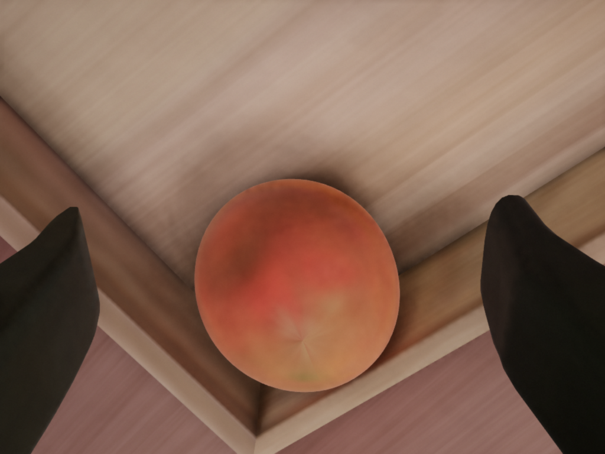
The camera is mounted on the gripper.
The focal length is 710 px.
[request] Range to the small round fruit located at (285,273)?
A) 16 centimetres
B) 8 centimetres
[reply] A)
[request] depth from camera for the spot at pixel (86,128)
A) 40 centimetres
B) 19 centimetres
[reply] B)
[request] Quick one: is the spot at pixel (238,317) leftward of the tool tip?
A) No
B) Yes
[reply] B)
